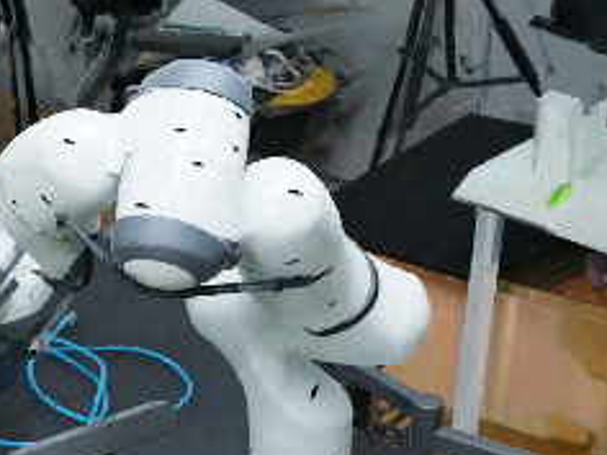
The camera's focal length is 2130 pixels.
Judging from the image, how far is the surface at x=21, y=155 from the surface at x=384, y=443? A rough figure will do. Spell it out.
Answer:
eighty-eight centimetres
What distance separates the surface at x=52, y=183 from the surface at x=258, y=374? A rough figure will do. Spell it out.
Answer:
thirty-nine centimetres
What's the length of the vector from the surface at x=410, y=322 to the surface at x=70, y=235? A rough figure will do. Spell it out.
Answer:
thirty-seven centimetres
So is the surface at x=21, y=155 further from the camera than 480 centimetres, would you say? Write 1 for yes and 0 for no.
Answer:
0
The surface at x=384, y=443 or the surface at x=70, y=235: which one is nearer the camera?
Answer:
the surface at x=70, y=235
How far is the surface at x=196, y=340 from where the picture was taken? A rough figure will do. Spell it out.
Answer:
two hundred ninety-nine centimetres
